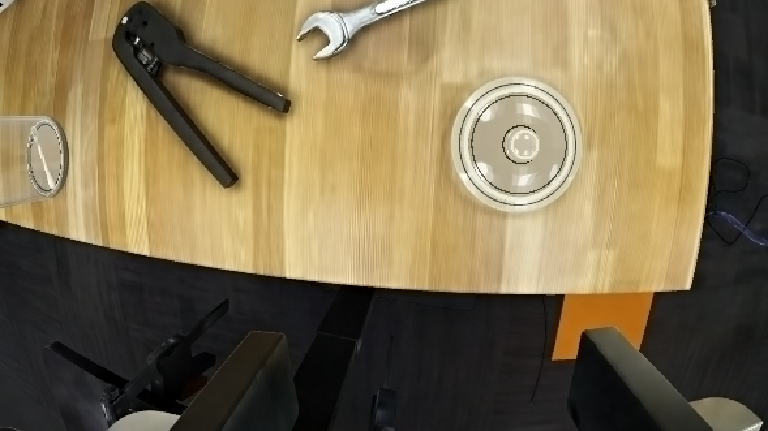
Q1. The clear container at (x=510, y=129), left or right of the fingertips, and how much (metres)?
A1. 0.057 m right

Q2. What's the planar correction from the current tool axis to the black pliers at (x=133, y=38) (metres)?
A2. 0.245 m left; 0.143 m up

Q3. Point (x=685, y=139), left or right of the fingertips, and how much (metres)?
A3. 0.212 m right

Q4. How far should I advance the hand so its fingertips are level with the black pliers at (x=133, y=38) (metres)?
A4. Around 0.193 m

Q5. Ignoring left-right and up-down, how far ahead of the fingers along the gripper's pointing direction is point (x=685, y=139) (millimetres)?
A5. Around 190 mm

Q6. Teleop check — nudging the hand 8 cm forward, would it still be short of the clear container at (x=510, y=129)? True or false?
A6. True

